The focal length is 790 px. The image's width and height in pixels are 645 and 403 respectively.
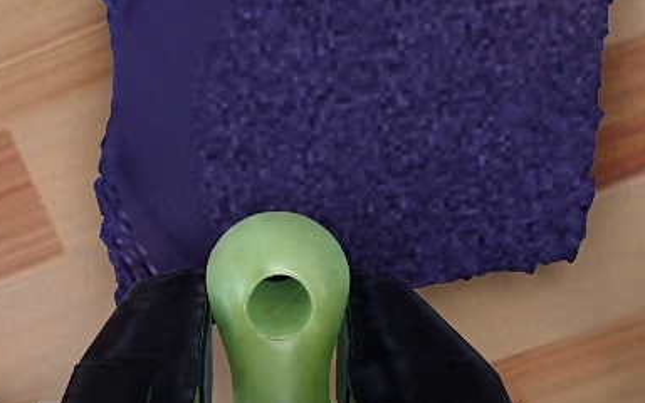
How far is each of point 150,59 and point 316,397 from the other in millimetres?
67

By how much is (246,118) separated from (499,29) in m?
0.051

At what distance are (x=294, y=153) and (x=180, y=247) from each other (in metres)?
0.029

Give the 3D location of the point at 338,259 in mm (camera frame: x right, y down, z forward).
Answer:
(2, 9, 127)

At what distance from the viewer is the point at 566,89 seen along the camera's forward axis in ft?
0.515

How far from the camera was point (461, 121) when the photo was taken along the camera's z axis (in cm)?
15.6

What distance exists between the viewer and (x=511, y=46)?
0.153 metres

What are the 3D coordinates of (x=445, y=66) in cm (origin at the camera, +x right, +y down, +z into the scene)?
(2.3, -2.6, 15.3)

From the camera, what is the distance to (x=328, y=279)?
4.85 inches

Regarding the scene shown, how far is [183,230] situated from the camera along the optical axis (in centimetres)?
15.5

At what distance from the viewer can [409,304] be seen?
12.9 centimetres

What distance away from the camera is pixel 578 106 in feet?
0.518

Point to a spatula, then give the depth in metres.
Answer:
(284, 370), 0.126 metres

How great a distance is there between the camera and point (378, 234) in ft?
0.528

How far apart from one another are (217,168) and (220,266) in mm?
33
